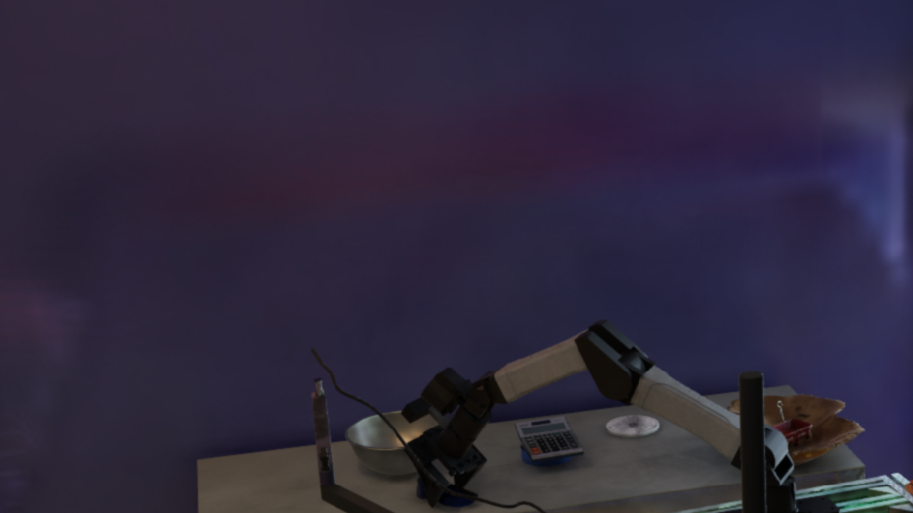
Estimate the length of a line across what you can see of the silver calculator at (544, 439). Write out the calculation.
Real size ≈ 10.3 cm
Endpoints: (521, 443), (574, 435)
Size in pixels = √((574 - 521)² + (443 - 435)²) = 54 px
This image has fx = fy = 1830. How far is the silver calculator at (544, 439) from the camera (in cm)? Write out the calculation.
Depth = focal length · real size / size in pixels = 1830 · 10.3 / 54 = 349.1 cm
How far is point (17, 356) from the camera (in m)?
3.428
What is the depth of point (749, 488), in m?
2.218
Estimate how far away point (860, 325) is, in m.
3.750
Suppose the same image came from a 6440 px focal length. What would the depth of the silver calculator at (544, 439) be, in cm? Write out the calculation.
Depth = focal length · real size / size in pixels = 6440 · 10.3 / 54 = 1228.4 cm
